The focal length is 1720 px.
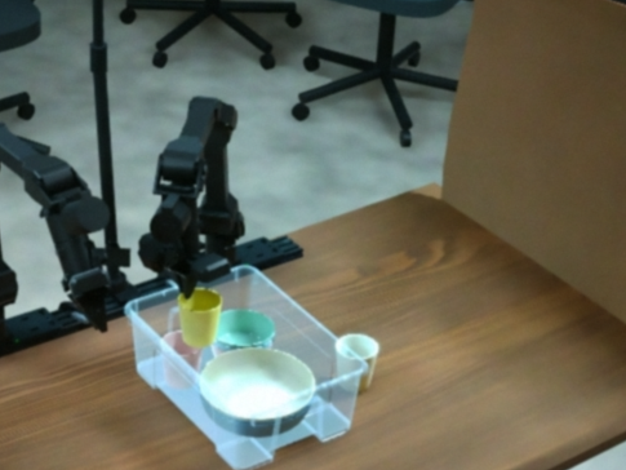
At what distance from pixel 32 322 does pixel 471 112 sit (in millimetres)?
1005

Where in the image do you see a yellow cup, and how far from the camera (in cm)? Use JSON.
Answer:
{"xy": [198, 319], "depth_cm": 294.9}

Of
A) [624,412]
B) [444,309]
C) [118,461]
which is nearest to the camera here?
[118,461]

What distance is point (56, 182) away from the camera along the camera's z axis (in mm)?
2731

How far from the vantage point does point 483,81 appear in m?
3.477

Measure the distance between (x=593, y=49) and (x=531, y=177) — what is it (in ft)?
1.141

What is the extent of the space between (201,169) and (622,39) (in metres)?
0.830

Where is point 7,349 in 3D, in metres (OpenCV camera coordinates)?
(-0.556, 0.208, 3.126)

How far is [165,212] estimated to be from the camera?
2819 mm

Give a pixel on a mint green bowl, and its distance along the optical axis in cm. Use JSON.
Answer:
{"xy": [247, 331], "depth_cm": 317.7}

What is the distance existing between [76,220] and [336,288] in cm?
83.4

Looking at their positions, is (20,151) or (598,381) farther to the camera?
(598,381)

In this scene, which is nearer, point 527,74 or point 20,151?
point 20,151

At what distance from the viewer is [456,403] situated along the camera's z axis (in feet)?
10.113

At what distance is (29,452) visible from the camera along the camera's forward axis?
2.899m

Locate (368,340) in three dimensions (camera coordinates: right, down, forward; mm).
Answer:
(100, 190, 3097)

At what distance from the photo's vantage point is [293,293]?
335.7 cm

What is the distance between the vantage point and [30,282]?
467.3cm

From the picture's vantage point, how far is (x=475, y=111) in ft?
11.558
